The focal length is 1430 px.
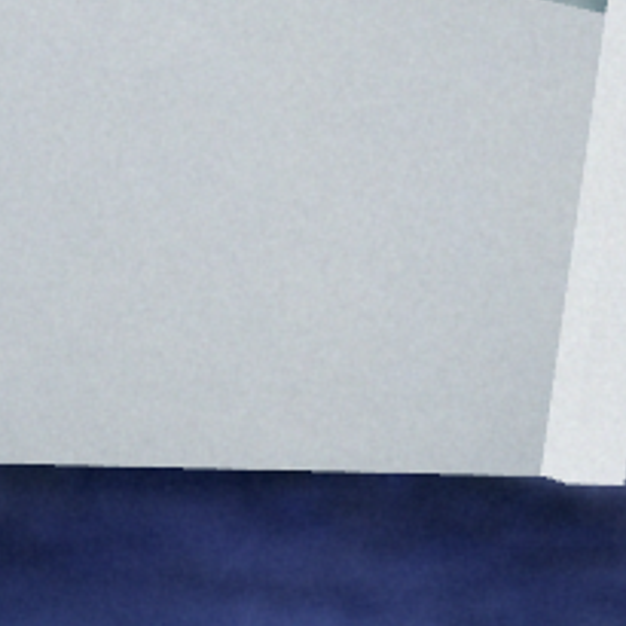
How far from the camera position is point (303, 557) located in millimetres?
600

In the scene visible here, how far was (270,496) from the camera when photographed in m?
0.73

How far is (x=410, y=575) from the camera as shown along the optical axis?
1.931 ft

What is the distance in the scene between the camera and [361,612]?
52.1 cm

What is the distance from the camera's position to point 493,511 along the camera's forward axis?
75.9 centimetres
